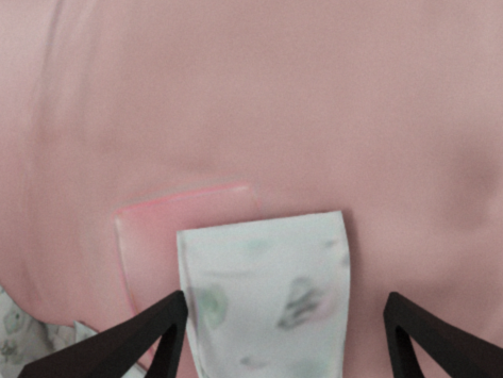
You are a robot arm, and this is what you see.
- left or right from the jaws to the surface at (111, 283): Left.
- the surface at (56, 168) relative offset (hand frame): Left 12.8 centimetres, then up 5.8 centimetres, then forward 2.9 centimetres.
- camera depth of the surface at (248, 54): 10.1 centimetres.
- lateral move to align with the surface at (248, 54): Left 1.6 centimetres.
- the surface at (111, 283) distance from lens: 12.2 centimetres.
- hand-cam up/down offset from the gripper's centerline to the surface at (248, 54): Up 10.0 centimetres.
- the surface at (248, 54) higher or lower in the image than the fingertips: Higher.
